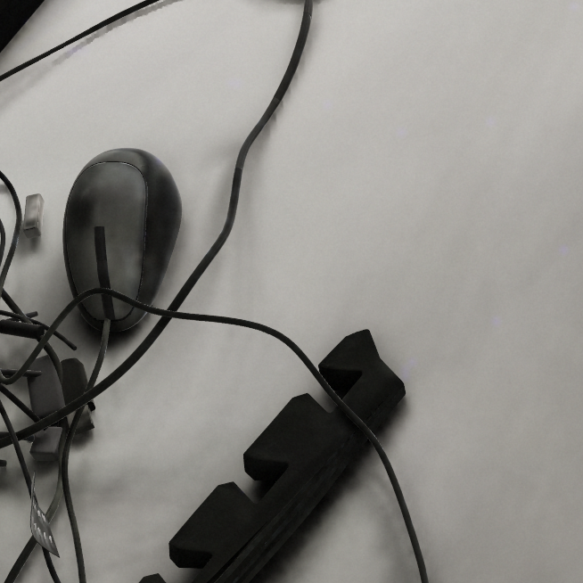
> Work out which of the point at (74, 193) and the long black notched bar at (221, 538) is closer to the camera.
The long black notched bar at (221, 538).
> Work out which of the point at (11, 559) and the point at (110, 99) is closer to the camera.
The point at (11, 559).
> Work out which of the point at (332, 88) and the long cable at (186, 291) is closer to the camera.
The long cable at (186, 291).
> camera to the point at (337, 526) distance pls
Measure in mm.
Roughly 769 mm.
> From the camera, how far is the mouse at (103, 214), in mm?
Roughly 882 mm.
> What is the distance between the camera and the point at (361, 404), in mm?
Roughly 795 mm.
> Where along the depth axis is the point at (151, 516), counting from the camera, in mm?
Roughly 799 mm.
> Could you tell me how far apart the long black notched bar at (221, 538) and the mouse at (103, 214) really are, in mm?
Roughly 208 mm.
